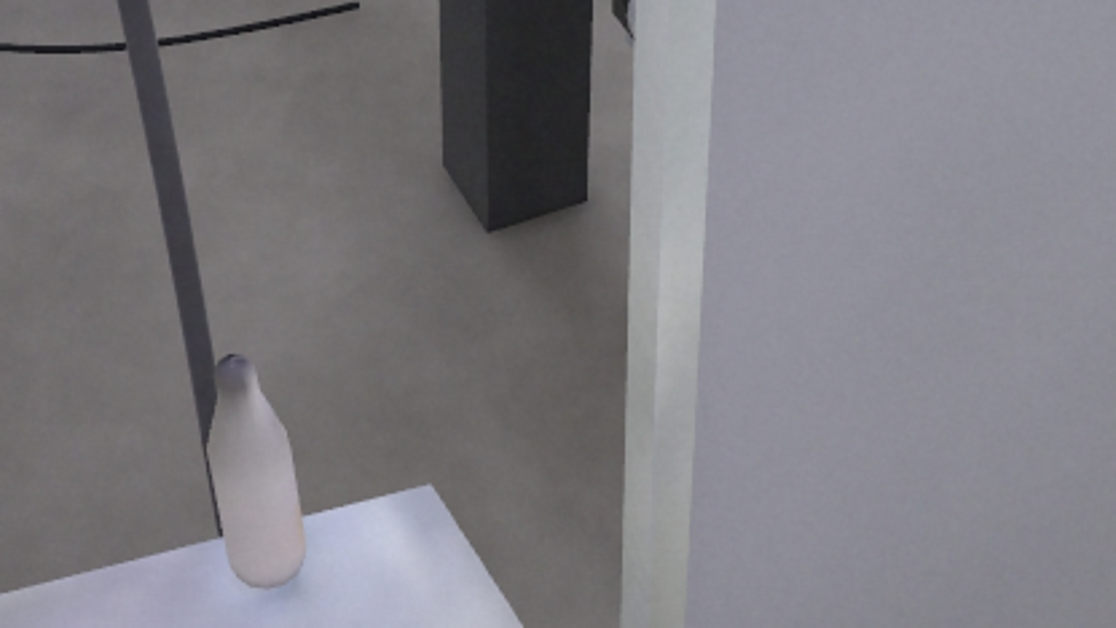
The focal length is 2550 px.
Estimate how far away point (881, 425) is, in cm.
160.8
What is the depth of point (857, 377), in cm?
156.2
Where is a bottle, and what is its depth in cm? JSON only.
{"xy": [245, 505], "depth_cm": 173.1}
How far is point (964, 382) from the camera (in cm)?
163.2
